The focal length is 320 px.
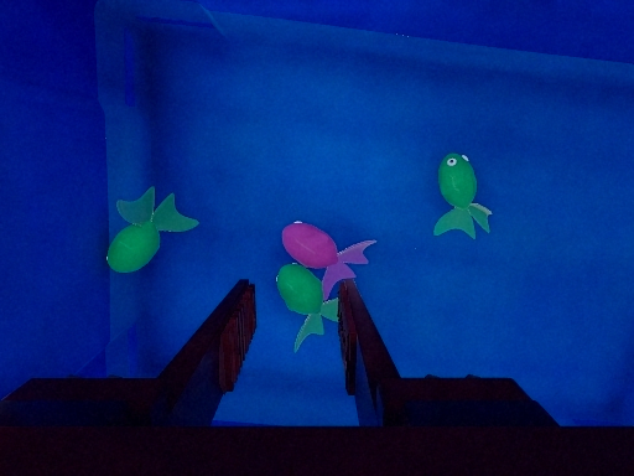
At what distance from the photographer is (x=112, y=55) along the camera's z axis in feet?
0.403

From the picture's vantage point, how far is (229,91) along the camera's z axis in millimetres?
145

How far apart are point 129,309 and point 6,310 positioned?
0.063m

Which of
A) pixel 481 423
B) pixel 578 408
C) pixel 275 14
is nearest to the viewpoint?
pixel 481 423

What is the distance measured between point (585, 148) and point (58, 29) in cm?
21.7

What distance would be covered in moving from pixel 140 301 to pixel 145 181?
61 millimetres

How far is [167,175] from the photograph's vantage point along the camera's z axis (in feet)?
0.503

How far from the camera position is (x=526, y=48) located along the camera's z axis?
0.112 meters

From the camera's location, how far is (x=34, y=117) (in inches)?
3.57

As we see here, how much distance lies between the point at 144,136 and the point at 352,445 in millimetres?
152

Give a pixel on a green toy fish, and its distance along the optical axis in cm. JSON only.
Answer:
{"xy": [136, 242], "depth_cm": 12.5}

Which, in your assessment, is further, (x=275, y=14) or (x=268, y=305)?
(x=268, y=305)

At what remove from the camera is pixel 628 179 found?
0.156 metres

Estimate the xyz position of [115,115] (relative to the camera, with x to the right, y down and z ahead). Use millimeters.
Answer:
(-80, -49, 126)

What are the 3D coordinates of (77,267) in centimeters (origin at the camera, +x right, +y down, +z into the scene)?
(-8.7, 1.1, 11.4)

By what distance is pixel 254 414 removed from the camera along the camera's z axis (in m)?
0.155

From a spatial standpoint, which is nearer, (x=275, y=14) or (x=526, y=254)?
(x=275, y=14)

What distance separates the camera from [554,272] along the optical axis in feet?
0.545
